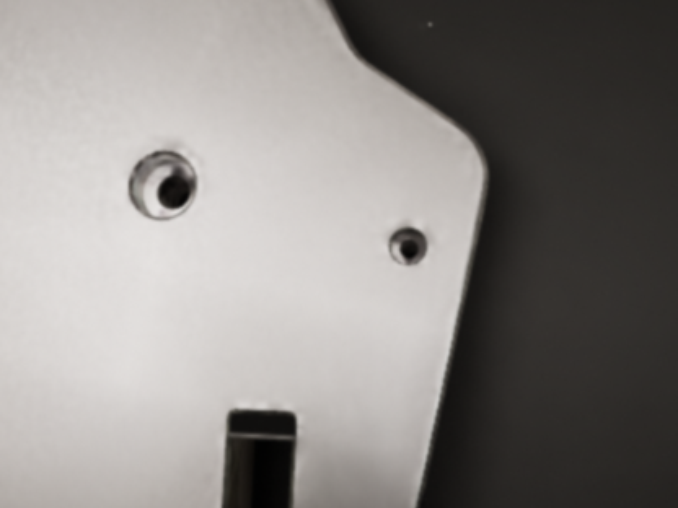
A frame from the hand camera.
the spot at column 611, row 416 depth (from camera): 0.177 metres
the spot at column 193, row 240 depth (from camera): 0.171 metres
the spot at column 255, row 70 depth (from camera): 0.174 metres
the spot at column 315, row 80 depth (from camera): 0.172 metres
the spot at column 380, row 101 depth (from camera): 0.170 metres
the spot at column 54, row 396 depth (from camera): 0.170 metres
